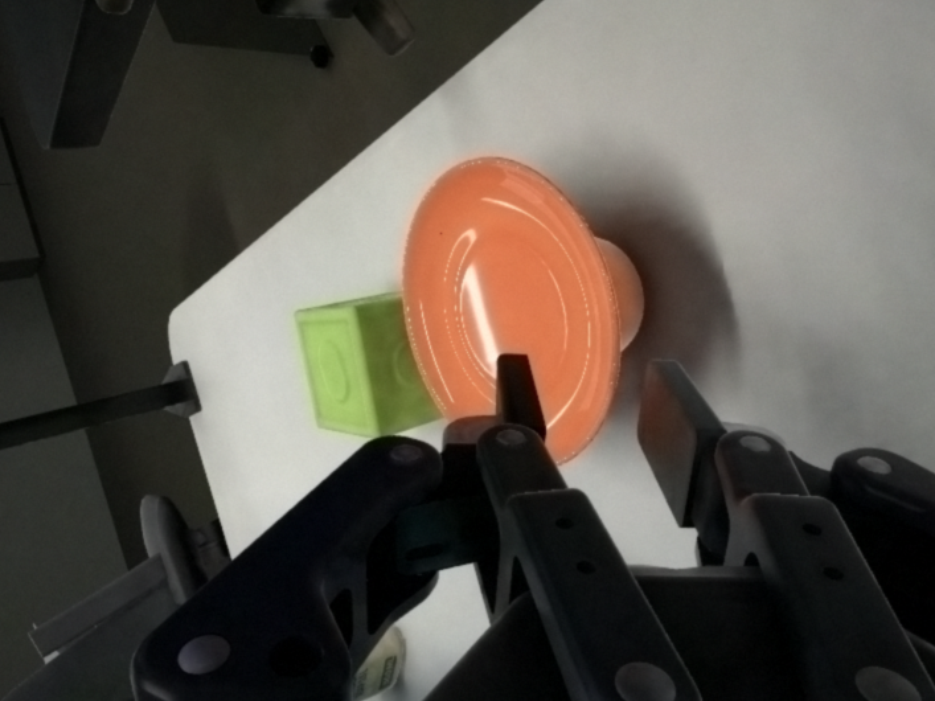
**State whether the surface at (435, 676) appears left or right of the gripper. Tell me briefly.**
Looks like left.

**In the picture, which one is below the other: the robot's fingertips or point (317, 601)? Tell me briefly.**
In the picture, point (317, 601) is below the robot's fingertips.

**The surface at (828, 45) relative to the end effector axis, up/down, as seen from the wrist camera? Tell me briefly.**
Moving 7.3 cm up aligns it.

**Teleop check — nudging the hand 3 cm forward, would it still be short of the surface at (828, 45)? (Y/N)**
Y

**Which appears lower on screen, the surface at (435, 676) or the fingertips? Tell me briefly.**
In the picture, the surface at (435, 676) appears lower than the fingertips.

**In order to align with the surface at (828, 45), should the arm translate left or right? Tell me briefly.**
Right, judging by the image.

